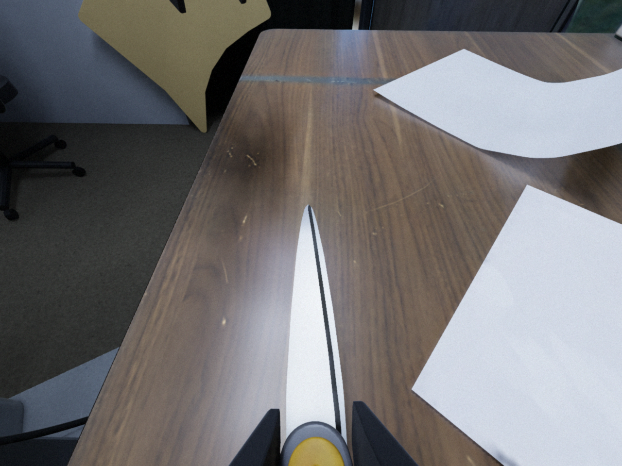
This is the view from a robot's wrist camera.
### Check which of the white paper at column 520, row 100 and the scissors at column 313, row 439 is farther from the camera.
the white paper

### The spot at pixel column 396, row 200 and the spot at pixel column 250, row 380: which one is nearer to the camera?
the spot at pixel column 250, row 380

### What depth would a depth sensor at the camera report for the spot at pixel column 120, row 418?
0.156 m

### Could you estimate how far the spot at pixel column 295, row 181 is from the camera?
0.275 m

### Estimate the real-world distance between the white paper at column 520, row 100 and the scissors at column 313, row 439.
0.464 m

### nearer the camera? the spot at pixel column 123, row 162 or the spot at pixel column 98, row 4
the spot at pixel column 98, row 4

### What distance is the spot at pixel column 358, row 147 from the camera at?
0.308 m

